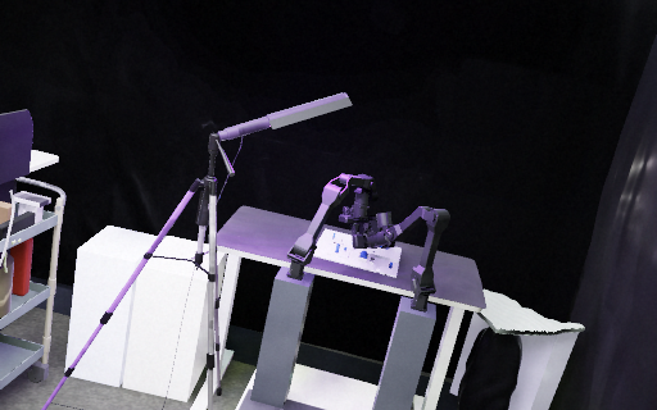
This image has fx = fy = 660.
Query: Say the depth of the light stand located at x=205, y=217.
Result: The camera sees the light stand located at x=205, y=217 at a depth of 253 centimetres.
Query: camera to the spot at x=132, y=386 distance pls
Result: The camera depth at the spot at x=132, y=386 is 312 centimetres.
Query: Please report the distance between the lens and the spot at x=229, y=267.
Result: The spot at x=229, y=267 appears at a camera distance of 307 centimetres.
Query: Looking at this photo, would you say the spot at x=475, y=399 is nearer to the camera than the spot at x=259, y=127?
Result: no
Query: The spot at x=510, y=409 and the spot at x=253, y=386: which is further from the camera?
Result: Depth comparison of the spot at x=510, y=409 and the spot at x=253, y=386: the farther is the spot at x=510, y=409.
